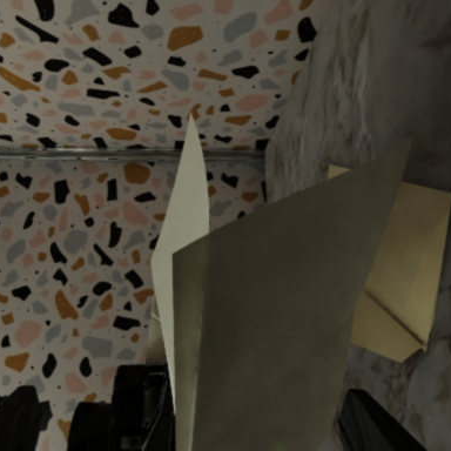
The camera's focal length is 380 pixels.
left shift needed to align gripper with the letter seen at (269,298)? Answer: Nope.
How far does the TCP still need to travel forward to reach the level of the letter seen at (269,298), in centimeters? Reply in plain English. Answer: To be level with the letter seen at (269,298), the gripper must still advance 3.3 cm.
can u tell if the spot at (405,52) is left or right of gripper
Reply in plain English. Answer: In this image, the spot at (405,52) sits on the gripper's right.
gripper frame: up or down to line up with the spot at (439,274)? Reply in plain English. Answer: In the gripper's own frame, the vertical direction toward the spot at (439,274) is down.
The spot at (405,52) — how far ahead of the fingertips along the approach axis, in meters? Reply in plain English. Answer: Along the tool axis, the spot at (405,52) sits beyond the tool tip by 0.261 m.
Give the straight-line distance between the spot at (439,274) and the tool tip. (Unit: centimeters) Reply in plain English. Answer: Distance from the claw tips to the spot at (439,274) is estimated at 22.3 cm.
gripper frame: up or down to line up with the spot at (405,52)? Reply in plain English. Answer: In the end effector's frame, the vertical direction toward the spot at (405,52) is up.
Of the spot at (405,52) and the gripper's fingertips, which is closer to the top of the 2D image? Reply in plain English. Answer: The spot at (405,52) is nearer the top of the 2D image than the gripper's fingertips.
